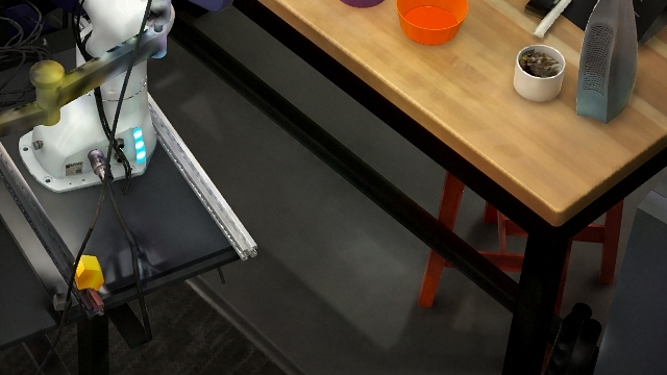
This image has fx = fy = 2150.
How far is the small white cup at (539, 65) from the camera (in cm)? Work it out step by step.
Actual span ≈ 9.6 cm
Endpoints: (533, 100), (544, 44)
Span in the image = √((544 − 533)² + (100 − 44)²) = 57 px
Distance from the camera = focal length × actual span ÷ span in the image = 2150 × 9.6 ÷ 57 = 362.1 cm
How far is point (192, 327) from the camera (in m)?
4.38
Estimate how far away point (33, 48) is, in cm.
359.9
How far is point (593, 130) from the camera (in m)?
3.46
